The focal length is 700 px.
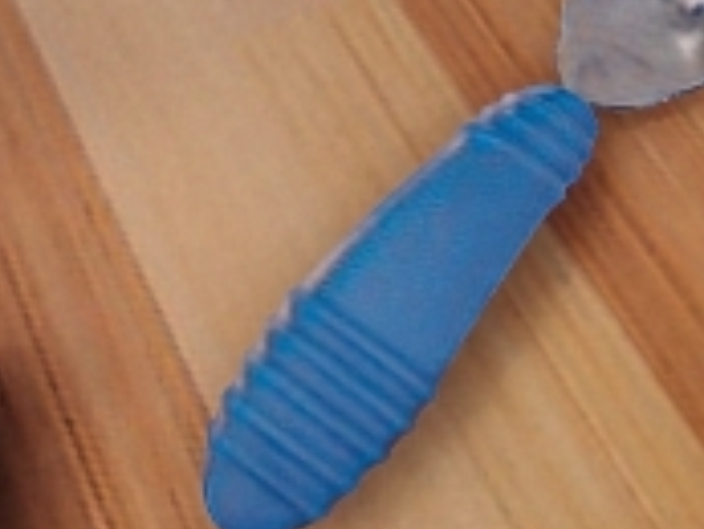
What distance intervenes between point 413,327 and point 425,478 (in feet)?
0.075

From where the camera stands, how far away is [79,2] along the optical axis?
0.143 m

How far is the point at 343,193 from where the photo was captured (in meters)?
0.119

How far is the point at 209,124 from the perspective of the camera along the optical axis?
0.128m

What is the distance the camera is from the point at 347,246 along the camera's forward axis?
9.7cm

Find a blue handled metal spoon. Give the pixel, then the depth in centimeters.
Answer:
(376, 290), 9.3 centimeters

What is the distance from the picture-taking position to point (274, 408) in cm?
9.2

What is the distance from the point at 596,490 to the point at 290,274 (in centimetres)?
5.6

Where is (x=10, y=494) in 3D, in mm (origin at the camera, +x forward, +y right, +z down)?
(107, -42, 31)

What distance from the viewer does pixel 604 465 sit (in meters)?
0.094

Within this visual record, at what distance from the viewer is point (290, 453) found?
0.090 meters

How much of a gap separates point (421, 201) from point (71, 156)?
61 mm

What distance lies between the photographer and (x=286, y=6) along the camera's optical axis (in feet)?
0.449

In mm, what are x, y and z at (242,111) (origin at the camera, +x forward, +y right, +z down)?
(128, -15, -25)
